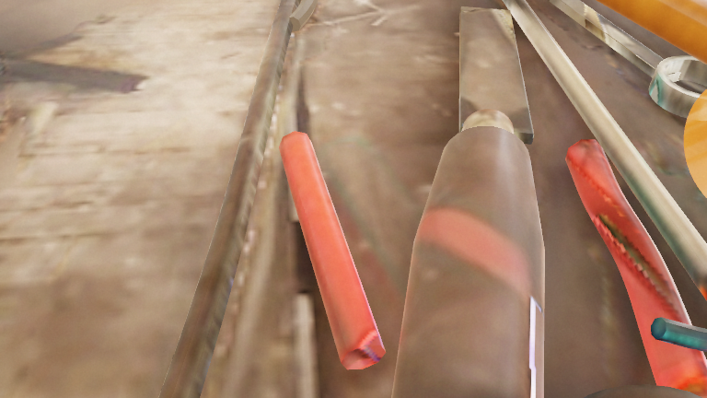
the red sleeve tube width across: 1 cm.
nearest to cam (the ring spanner|the red sleeve tube): The red sleeve tube.
